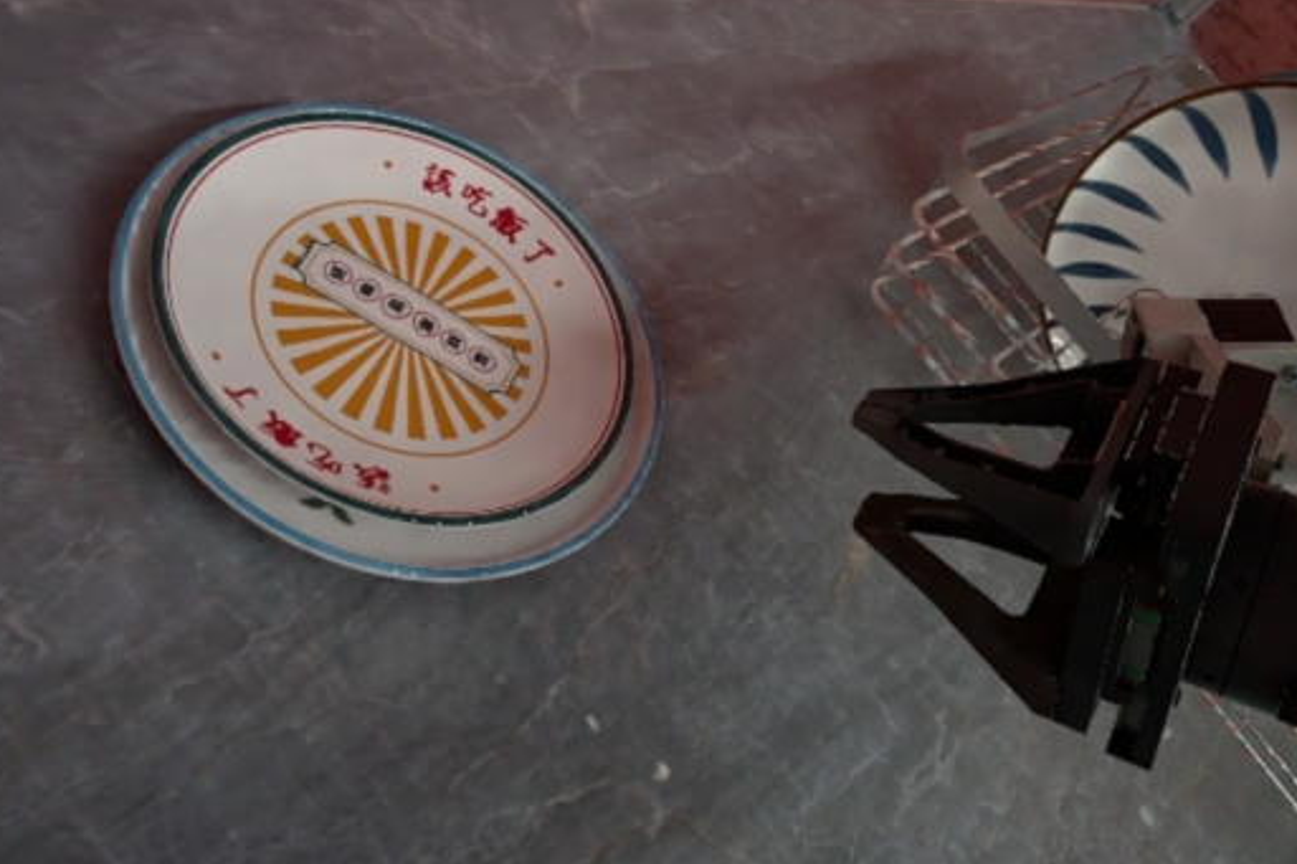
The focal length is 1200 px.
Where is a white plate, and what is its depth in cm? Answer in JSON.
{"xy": [383, 373], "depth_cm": 42.2}
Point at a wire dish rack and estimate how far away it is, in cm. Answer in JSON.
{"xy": [981, 201], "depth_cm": 50.5}
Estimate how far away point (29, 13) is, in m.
0.459
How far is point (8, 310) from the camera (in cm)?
38.6
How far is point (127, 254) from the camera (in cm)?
39.4
